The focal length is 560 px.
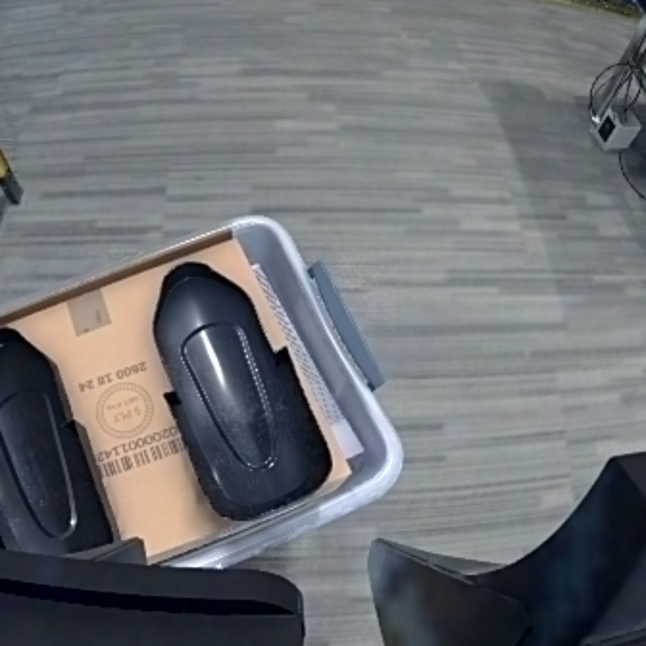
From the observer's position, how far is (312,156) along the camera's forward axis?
1553 millimetres

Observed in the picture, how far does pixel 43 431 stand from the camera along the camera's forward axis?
0.581 m

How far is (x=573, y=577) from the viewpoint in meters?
0.060

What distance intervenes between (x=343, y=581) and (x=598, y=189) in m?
1.376

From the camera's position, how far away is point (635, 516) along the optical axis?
0.165 ft

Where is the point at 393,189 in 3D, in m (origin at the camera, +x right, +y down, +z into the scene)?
(0.200, -0.367, 1.534)

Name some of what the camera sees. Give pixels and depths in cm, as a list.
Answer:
- black tray (275, 452): 60.9 cm

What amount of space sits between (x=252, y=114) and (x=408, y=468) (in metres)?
1.093

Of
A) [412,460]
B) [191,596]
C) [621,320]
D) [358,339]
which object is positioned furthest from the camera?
[621,320]

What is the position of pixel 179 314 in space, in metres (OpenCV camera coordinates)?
(-0.173, -0.010, 0.667)

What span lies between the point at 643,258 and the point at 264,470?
145.4cm

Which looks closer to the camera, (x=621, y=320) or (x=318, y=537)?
(x=318, y=537)

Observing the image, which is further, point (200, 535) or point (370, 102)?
point (370, 102)

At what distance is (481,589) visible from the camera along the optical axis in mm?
83

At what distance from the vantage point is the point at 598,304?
145.6 cm

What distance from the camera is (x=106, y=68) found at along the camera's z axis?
1.643m

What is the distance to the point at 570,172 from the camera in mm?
1651

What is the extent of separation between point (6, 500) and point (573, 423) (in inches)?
48.88
